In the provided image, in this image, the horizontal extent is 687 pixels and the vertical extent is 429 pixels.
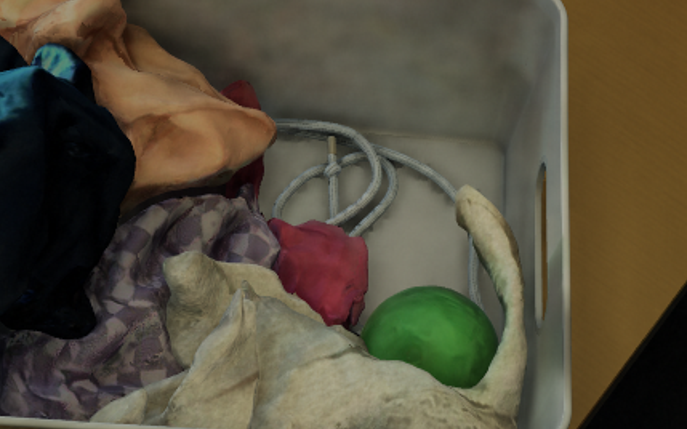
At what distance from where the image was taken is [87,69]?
3.195 feet

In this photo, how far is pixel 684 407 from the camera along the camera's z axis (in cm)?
187.2

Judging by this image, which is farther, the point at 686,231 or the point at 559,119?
the point at 686,231

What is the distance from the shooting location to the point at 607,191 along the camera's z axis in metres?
1.140

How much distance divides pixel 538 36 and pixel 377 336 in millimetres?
205

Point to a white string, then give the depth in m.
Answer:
(313, 132), 1.136 m

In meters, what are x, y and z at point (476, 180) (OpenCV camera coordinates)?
(0.086, -0.022, 1.134)

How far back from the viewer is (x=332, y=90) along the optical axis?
111.2 cm

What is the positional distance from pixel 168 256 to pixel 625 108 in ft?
1.123

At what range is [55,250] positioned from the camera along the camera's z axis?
92.3cm

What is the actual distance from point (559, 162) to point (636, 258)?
0.591ft

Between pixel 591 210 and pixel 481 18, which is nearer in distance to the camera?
pixel 481 18

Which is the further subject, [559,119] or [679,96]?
[679,96]

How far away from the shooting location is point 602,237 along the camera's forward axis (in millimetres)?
1123

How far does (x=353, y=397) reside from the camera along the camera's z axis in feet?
3.094

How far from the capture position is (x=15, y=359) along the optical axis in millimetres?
956

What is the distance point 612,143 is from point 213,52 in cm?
27.3

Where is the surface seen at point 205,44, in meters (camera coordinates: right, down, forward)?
(-0.084, -0.104, 1.078)
